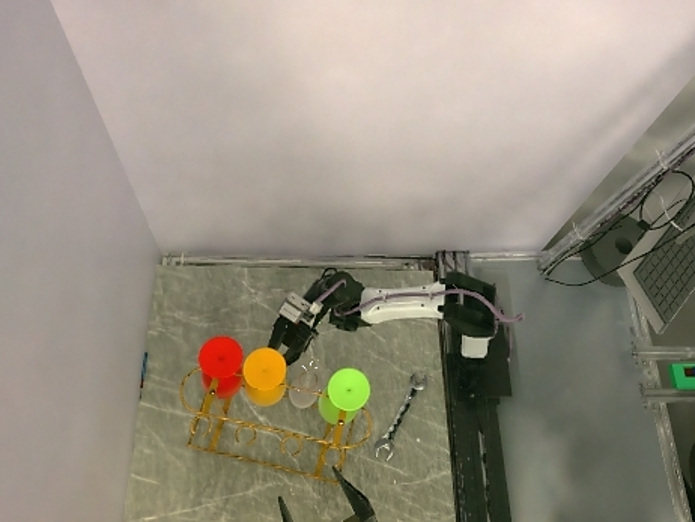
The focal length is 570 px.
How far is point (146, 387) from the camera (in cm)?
128.7
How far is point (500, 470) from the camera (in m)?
1.334
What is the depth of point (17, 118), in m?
0.633
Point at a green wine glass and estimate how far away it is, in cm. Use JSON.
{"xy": [342, 391], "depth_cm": 101.9}
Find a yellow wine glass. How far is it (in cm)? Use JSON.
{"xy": [265, 370], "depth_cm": 101.6}
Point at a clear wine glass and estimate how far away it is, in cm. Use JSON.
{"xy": [309, 369], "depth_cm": 102.3}
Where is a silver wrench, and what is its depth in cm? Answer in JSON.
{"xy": [393, 429], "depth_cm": 132.9}
